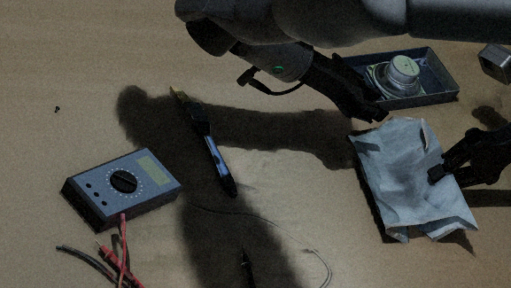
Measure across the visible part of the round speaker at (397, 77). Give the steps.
Real span: about 5.6 cm
Endpoints: (375, 83), (419, 72)
Apparent span = sqrt((419 - 375)^2 + (83 - 72)^2) = 45 px
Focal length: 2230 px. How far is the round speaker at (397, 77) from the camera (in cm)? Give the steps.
Distance = focal length * real span / apparent span = 2230 * 5.6 / 45 = 277.5 cm
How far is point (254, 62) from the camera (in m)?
2.488
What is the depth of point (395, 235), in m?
2.579
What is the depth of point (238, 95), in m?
2.662
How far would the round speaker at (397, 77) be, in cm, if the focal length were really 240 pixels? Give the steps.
Distance = focal length * real span / apparent span = 240 * 5.6 / 45 = 29.9 cm
